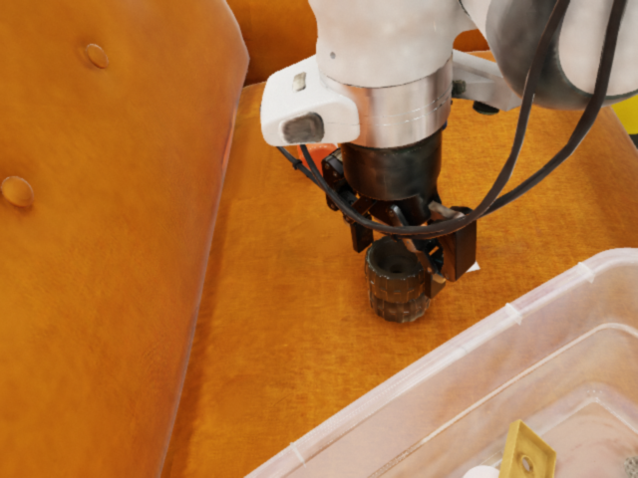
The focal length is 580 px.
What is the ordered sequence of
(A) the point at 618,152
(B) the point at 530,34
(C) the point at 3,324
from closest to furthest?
(B) the point at 530,34, (C) the point at 3,324, (A) the point at 618,152

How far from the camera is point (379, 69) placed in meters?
0.342

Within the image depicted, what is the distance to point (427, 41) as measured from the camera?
33.9 cm

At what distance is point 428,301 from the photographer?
547 millimetres

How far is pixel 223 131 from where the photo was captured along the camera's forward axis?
702 millimetres

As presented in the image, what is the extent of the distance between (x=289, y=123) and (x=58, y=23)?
0.248 meters

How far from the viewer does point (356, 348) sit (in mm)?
536

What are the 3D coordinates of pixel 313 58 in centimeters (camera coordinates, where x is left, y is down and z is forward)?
(0.4, -12.8, 41.1)

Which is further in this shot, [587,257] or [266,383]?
[587,257]

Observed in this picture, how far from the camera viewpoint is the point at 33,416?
0.339 meters

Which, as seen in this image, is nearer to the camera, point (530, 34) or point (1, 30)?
point (530, 34)

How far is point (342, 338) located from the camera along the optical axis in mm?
546

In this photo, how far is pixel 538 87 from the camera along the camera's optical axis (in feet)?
0.906

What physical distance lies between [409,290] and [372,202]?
9.6 cm

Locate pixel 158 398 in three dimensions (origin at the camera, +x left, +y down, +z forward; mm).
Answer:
(125, 124, 451)

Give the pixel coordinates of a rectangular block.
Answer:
(520, 441)

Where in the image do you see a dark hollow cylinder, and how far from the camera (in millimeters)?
(389, 313), 539 millimeters

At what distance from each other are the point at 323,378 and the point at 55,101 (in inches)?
12.57

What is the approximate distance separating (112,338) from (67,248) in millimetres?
70
